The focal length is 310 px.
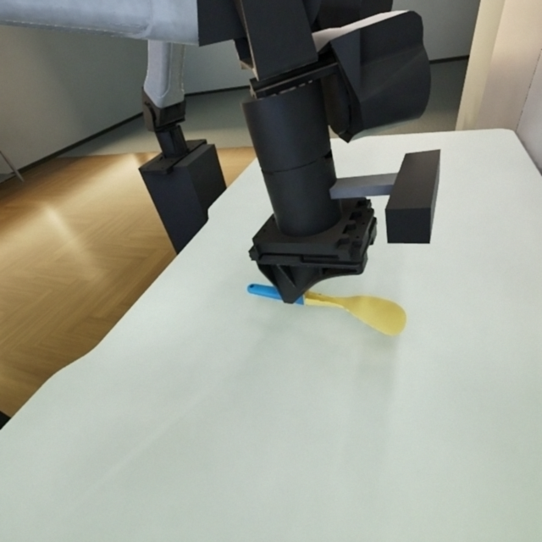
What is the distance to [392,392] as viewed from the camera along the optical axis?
0.947 ft

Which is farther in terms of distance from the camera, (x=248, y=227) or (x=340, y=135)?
(x=248, y=227)

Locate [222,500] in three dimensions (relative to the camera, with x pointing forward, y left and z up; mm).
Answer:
(246, 39, -183)

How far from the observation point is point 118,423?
311mm

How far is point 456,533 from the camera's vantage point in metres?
0.208

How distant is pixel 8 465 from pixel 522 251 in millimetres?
627

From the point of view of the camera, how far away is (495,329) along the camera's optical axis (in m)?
0.321

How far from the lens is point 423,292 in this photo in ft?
1.230

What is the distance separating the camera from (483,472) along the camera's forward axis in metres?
0.231

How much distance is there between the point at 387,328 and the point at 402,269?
0.149m

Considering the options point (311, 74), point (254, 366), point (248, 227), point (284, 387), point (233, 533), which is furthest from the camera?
point (248, 227)

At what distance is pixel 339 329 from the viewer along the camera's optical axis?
35.5 cm

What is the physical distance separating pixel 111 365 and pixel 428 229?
369 millimetres

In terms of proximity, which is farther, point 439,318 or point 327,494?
point 439,318

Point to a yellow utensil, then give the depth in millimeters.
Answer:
[378,308], 300 millimeters

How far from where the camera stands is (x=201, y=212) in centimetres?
76.2

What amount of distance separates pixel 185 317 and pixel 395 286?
0.277 meters

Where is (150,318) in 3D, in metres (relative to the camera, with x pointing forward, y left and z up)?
(0.423, 0.166, -0.065)
